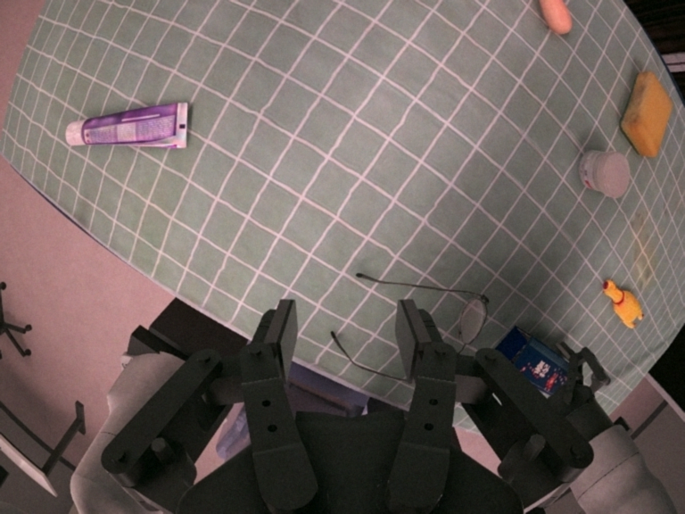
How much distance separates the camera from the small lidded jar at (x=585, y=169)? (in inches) 10.5 in
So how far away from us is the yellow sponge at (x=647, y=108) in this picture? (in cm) 21.0 cm
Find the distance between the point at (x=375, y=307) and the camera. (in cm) 34.3 cm
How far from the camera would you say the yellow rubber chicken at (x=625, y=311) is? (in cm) 32.5 cm
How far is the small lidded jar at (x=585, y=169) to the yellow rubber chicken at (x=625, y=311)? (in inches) 10.0 in
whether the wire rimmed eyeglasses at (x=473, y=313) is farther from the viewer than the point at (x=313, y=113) yep
